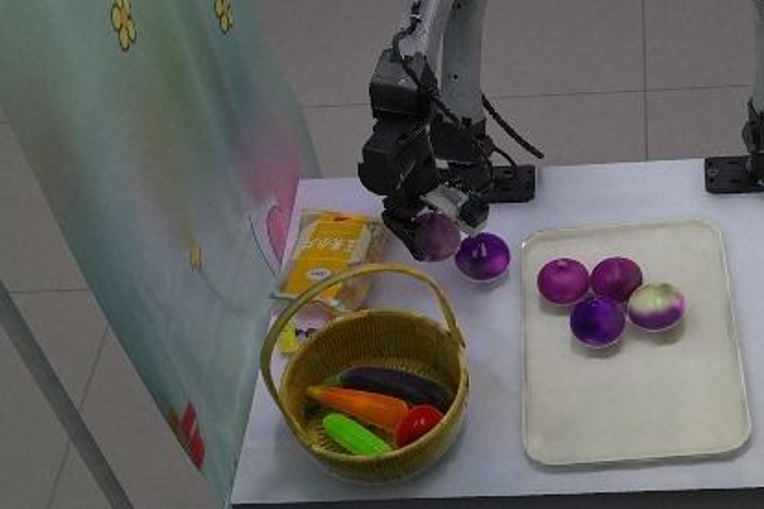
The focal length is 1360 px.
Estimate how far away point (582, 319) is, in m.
1.85
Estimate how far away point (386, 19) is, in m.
3.68
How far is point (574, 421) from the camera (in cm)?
180.5
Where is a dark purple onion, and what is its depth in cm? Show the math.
Pixel: (596, 314)
Edge pixels: (570, 321), (625, 321)
Apparent size = 625 − 570 = 55 px
Actual size ≈ 7.5 cm
Depth = focal length × actual size ÷ apparent size = 1360 × 7.5 ÷ 55 = 185.5 cm
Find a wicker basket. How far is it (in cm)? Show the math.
Pixel: (333, 355)
Edge pixels: (284, 419), (461, 331)
Apparent size = √((461 − 284)² + (419 − 331)²) = 198 px
Actual size ≈ 25.5 cm
Depth = focal length × actual size ÷ apparent size = 1360 × 25.5 ÷ 198 = 175.2 cm
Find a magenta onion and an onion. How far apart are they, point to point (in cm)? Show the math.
Magenta onion: at (569, 277), depth ≈ 190.6 cm
Onion: at (668, 307), depth ≈ 184.9 cm
Difference in the image plane ≈ 14.0 cm
Depth difference = 190.6 − 184.9 = 5.7 cm
Distance = √(difference in the image plane² + depth difference²) = √(14.0² + 5.7²) = 15.1 cm
